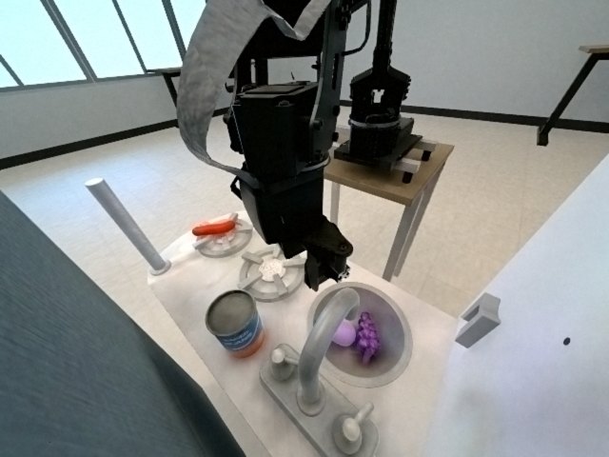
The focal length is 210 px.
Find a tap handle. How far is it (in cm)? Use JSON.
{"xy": [281, 370], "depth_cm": 25.5}
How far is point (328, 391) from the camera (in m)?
0.258
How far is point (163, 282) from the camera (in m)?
0.414
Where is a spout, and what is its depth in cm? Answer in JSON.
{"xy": [321, 330], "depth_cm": 17.2}
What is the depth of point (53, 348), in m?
0.134
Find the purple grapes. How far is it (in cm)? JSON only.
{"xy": [371, 345], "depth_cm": 32.4}
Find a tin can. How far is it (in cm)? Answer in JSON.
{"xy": [240, 334], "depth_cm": 25.1}
